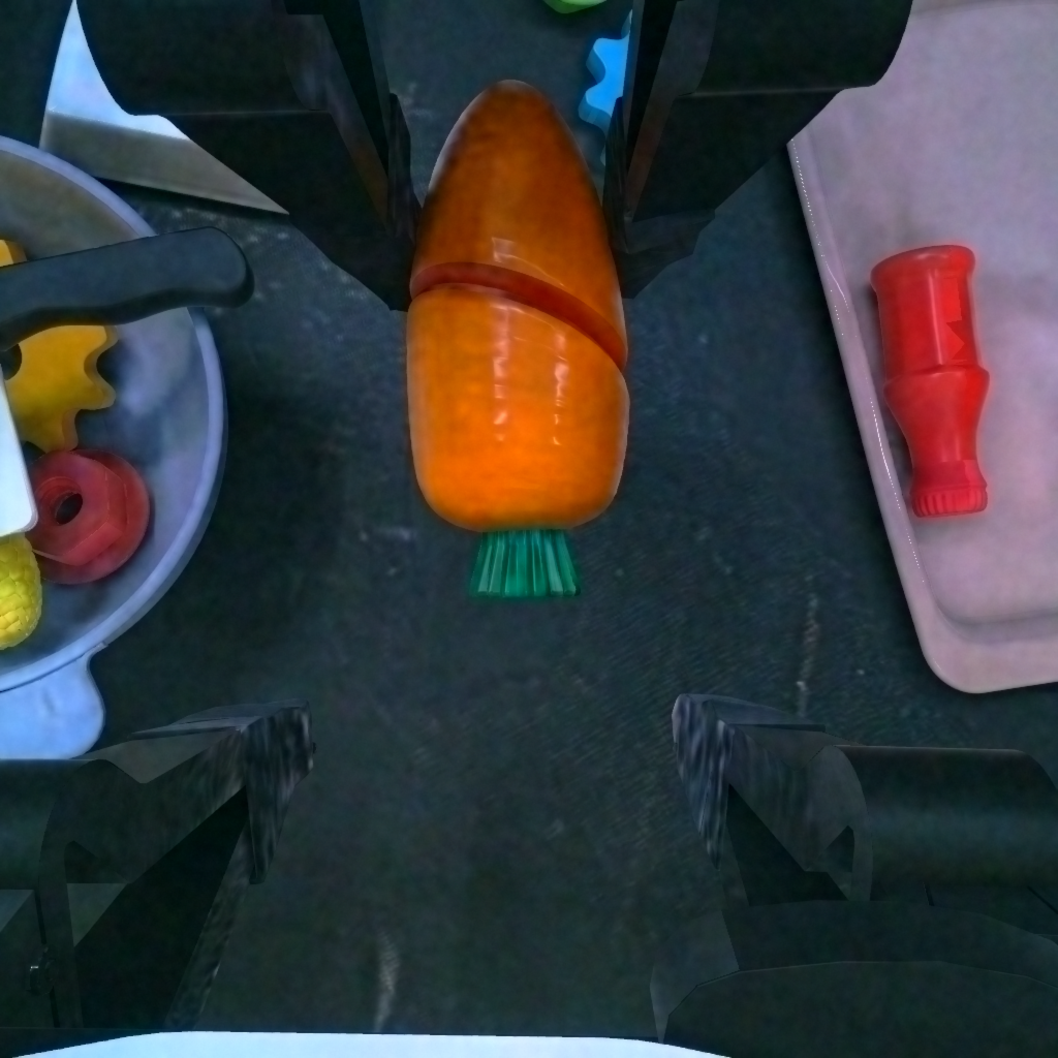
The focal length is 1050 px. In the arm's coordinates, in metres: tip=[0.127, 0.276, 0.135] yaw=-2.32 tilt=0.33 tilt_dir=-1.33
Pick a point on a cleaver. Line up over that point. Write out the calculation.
Cleaver: at (185, 278)
Spot straight below the gripper: (436, 686)
Offset right in the picture ~ -0.058 m
Offset up in the picture ~ 0.088 m
Picture right, in the arm's axes = (cos(yaw), sin(yaw)) = (cos(-2.32), sin(-2.32)) = (-0.681, -0.732)
Picture up, in the arm's axes = (-sin(yaw), cos(yaw)) = (0.732, -0.681)
Move = offset right * picture right + offset up * picture up = -0.058 * (-0.681, -0.732) + 0.088 * (0.732, -0.681) = (0.104, -0.017) m
Goal = tip + move = (0.127, 0.276) + (0.104, -0.017) = (0.231, 0.259) m
Length of the move = sqrt(0.104**2 + (-0.017)**2) = 0.105 m
Lined up to begin with (within 0.02 m)? 0.105 >= 0.02, so no
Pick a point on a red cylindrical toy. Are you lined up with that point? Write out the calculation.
Red cylindrical toy: at (947, 392)
Spot straight below the gripper: (436, 686)
Offset right in the picture ~ 0.137 m
Offset up in the picture ~ 0.079 m
Picture right, in the arm's axes = (cos(yaw), sin(yaw)) = (cos(-2.32), sin(-2.32)) = (-0.681, -0.732)
Picture up, in the arm's axes = (-sin(yaw), cos(yaw)) = (0.732, -0.681)
Move = offset right * picture right + offset up * picture up = 0.137 * (-0.681, -0.732) + 0.079 * (0.732, -0.681) = (-0.035, -0.154) m
Goal = tip + move = (0.127, 0.276) + (-0.035, -0.154) = (0.092, 0.122) m
Length of the move = sqrt((-0.035)**2 + (-0.154)**2) = 0.158 m
Lined up (within 0.02 m)? 0.158 >= 0.02, so no
